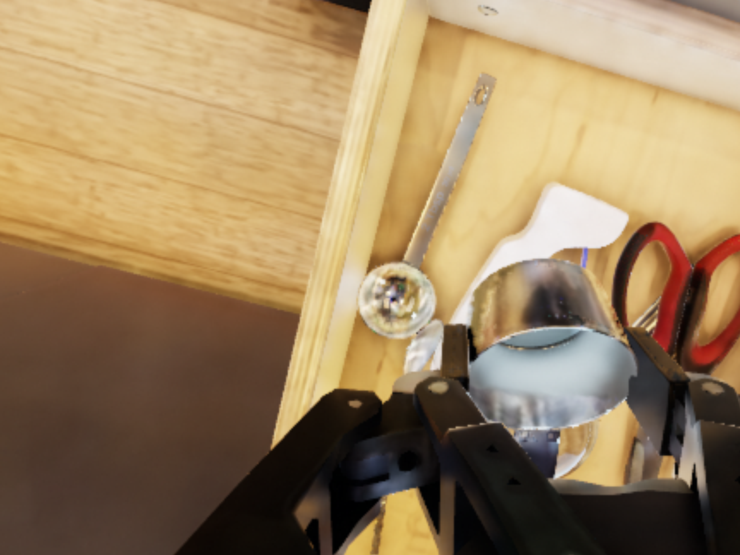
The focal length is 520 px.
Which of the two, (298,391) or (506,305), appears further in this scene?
(298,391)

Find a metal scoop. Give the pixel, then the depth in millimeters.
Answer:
(393, 285), 302 millimeters

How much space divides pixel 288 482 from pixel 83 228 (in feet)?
3.370

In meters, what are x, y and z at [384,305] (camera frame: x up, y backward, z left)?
(-0.015, -0.304, -0.012)

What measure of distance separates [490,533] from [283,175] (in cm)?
88.4

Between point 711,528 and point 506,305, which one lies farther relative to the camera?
point 506,305

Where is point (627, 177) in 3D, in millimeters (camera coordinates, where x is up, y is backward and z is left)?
(56, -263, -145)

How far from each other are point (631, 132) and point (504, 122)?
7.1cm

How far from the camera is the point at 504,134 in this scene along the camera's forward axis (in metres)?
0.270

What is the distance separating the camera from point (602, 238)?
0.255 m

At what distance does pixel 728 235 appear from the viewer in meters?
0.261

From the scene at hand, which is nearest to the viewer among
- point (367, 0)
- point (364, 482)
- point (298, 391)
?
point (364, 482)

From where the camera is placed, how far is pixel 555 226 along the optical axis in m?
0.259

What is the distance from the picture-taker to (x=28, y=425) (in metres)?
0.532

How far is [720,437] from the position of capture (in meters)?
0.087

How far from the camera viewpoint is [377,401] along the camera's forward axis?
0.116 meters

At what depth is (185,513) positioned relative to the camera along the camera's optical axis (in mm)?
460

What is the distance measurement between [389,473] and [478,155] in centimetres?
20.2
